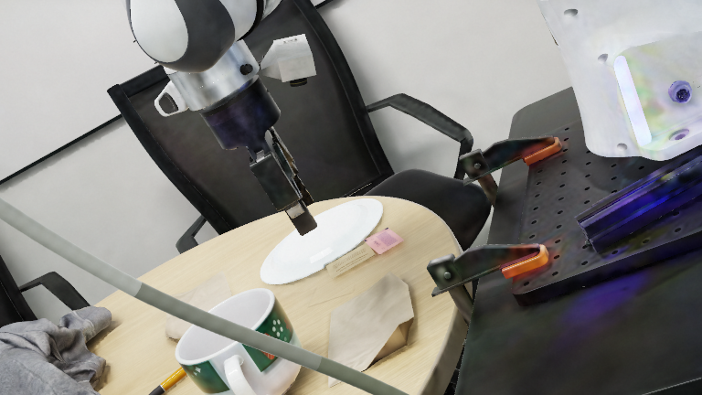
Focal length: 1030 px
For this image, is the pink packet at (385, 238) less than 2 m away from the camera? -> yes
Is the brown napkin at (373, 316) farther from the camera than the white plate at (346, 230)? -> no
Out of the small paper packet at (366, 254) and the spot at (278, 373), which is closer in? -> the spot at (278, 373)
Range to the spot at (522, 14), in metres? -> around 2.19 m
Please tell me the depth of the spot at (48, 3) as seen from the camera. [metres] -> around 2.21 m
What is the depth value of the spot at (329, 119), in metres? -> around 2.14 m
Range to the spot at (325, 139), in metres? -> around 2.16 m
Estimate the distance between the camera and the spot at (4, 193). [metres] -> around 2.43 m
